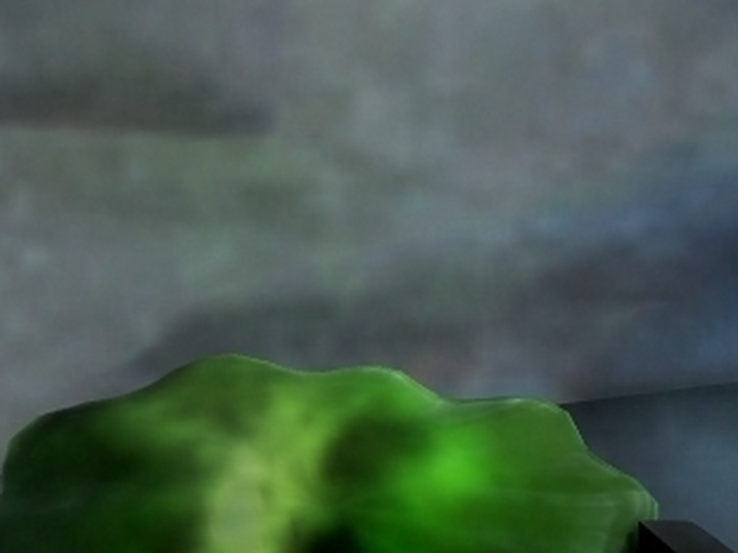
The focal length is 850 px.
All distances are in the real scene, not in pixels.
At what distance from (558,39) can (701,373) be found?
0.293 ft

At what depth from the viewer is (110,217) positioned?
0.095 meters

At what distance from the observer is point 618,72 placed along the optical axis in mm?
100

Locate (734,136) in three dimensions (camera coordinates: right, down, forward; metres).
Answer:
(0.045, -0.017, 0.114)

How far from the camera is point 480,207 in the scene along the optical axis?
111 millimetres

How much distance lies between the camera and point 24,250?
9.5 cm

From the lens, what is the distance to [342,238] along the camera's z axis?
0.109 m

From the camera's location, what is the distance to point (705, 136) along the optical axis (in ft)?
0.369

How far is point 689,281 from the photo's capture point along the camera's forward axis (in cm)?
13.7

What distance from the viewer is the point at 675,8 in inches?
3.76

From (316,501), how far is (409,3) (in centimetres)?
4.9

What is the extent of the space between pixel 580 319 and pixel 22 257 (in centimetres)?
8.4

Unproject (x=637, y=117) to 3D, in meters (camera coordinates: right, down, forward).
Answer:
(0.031, -0.019, 0.107)

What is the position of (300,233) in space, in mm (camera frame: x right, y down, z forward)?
(-9, -5, 106)

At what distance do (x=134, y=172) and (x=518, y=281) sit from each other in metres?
0.059

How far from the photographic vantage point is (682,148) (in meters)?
0.113

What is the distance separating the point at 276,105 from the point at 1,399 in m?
0.060
